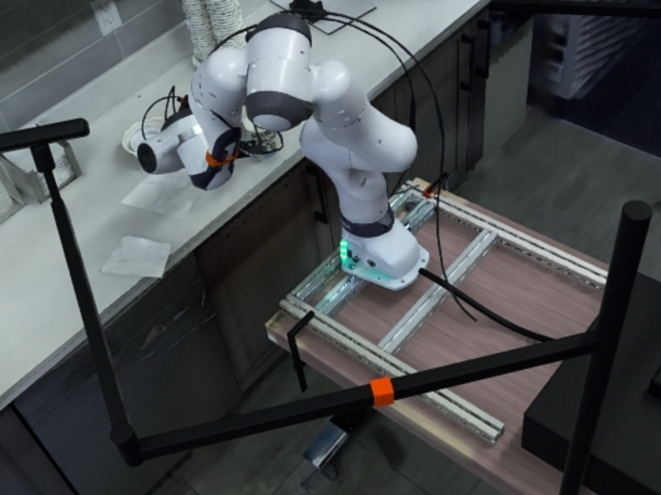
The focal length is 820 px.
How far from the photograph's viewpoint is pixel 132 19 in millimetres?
2339

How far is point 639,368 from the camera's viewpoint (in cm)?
161.3

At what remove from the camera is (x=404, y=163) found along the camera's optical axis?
5.594 ft

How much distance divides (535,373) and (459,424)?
0.21m

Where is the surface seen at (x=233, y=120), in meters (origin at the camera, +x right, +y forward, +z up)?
(-0.190, 1.604, 0.250)

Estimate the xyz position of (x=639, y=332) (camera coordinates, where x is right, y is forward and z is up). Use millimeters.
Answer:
(619, 1668, -170)

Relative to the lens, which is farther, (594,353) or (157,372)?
(157,372)

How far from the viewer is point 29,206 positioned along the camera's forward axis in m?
2.15

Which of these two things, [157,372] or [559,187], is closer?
[157,372]

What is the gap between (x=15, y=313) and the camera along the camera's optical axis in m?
1.90

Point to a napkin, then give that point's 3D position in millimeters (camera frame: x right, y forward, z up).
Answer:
[132, 253], at (-483, 1992, -15)

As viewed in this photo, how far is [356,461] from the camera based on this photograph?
2.50 metres

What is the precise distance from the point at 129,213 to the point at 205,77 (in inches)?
27.80

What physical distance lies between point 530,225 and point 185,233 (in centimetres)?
151.6

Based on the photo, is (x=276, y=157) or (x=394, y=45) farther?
(x=394, y=45)

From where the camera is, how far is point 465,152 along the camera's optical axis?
9.986 ft

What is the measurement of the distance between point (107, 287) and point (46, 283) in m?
0.16

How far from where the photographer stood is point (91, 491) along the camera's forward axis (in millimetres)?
2170
